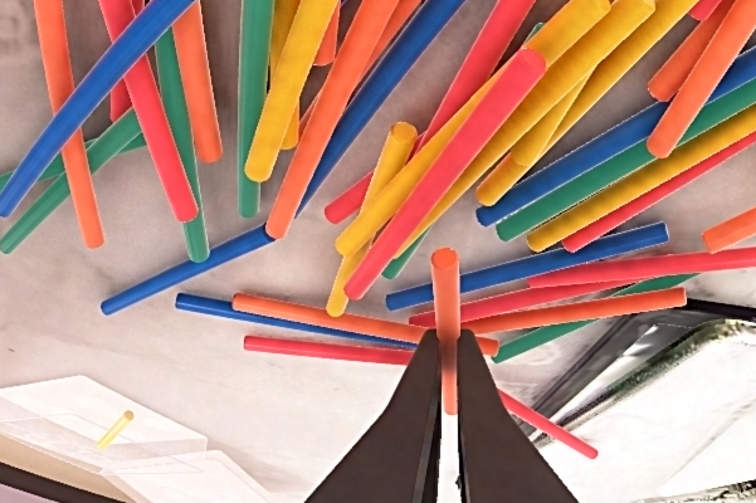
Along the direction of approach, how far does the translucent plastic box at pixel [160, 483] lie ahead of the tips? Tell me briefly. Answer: About 70mm.
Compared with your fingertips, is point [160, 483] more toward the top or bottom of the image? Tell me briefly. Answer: Point [160, 483] is closer to the bottom edge than the fingertips.
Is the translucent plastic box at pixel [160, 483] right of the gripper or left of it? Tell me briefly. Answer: Going by the photo, left.
